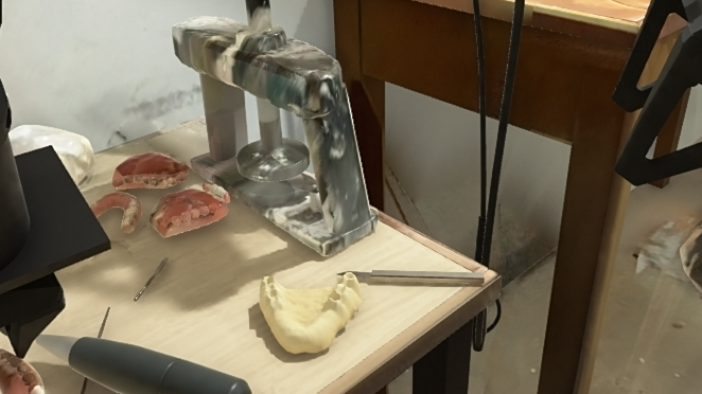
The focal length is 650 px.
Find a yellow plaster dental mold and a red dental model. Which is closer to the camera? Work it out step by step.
Yellow plaster dental mold: pixel (303, 312), depth ~ 40.1 cm
Red dental model: pixel (152, 165), depth ~ 53.9 cm
Comparison: 40.1 < 53.9
Closer to the camera: yellow plaster dental mold
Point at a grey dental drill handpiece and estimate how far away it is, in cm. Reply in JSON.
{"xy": [194, 390], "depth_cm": 32.7}
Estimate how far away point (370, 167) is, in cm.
87.0
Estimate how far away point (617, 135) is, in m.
0.565
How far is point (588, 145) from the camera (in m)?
0.591
